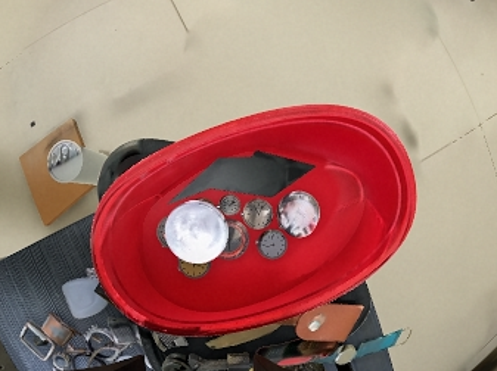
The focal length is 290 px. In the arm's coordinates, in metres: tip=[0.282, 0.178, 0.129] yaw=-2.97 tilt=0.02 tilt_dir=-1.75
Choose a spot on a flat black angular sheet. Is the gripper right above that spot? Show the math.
Flat black angular sheet: pixel (269, 170)
Going straight down, the gripper lands at: (202, 333)
Gap right in the image ≈ 0.049 m
Gap up in the image ≈ 0.109 m
Image right, in the arm's axes = (cos(yaw), sin(yaw)) = (cos(-2.97), sin(-2.97)) = (-0.985, -0.171)
Image up, in the arm's axes = (-sin(yaw), cos(yaw)) = (0.171, -0.985)
Move = gap right * image right + gap up * image up = 0.049 * (-0.985, -0.171) + 0.109 * (0.171, -0.985) = (-0.030, -0.116) m
Target = tip + move = (0.282, 0.178) + (-0.030, -0.116) = (0.252, 0.062) m
Distance to move = sqrt((-0.030)^2 + (-0.116)^2) = 0.120 m
Lined up (within 0.02 m)? 0.120 >= 0.02, so no
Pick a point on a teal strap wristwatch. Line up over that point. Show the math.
Teal strap wristwatch: pixel (348, 355)
Going straight down, the gripper lands at: (202, 333)
Gap right in the image ≈ 0.136 m
Gap up in the image ≈ -0.069 m
Image right, in the arm's axes = (cos(yaw), sin(yaw)) = (cos(-2.97), sin(-2.97)) = (-0.985, -0.171)
Image up, in the arm's axes = (-sin(yaw), cos(yaw)) = (0.171, -0.985)
Move = gap right * image right + gap up * image up = 0.136 * (-0.985, -0.171) + (-0.069) * (0.171, -0.985) = (-0.146, 0.045) m
Target = tip + move = (0.282, 0.178) + (-0.146, 0.045) = (0.136, 0.223) m
Distance to move = sqrt((-0.146)^2 + 0.045^2) = 0.153 m
Lined up to begin with (within 0.02 m)? 0.153 >= 0.02, so no
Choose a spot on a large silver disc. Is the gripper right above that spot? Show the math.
Large silver disc: pixel (207, 234)
Going straight down, the gripper lands at: (202, 333)
Gap right in the image ≈ 0.003 m
Gap up in the image ≈ 0.061 m
Image right, in the arm's axes = (cos(yaw), sin(yaw)) = (cos(-2.97), sin(-2.97)) = (-0.985, -0.171)
Image up, in the arm's axes = (-sin(yaw), cos(yaw)) = (0.171, -0.985)
Move = gap right * image right + gap up * image up = 0.003 * (-0.985, -0.171) + 0.061 * (0.171, -0.985) = (0.007, -0.061) m
Target = tip + move = (0.282, 0.178) + (0.007, -0.061) = (0.289, 0.117) m
Distance to move = sqrt(0.007^2 + (-0.061)^2) = 0.061 m
Lined up (within 0.02 m)? 0.061 >= 0.02, so no
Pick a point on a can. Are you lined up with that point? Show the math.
Can: pixel (70, 161)
Going straight down, the gripper lands at: (202, 333)
Gap right in the image ≈ -0.204 m
Gap up in the image ≈ 0.136 m
Image right, in the arm's axes = (cos(yaw), sin(yaw)) = (cos(-2.97), sin(-2.97)) = (-0.985, -0.171)
Image up, in the arm's axes = (-sin(yaw), cos(yaw)) = (0.171, -0.985)
Move = gap right * image right + gap up * image up = -0.204 * (-0.985, -0.171) + 0.136 * (0.171, -0.985) = (0.224, -0.099) m
Target = tip + move = (0.282, 0.178) + (0.224, -0.099) = (0.506, 0.079) m
Distance to move = sqrt(0.224^2 + (-0.099)^2) = 0.245 m
Lined up (within 0.02 m)? 0.245 >= 0.02, so no
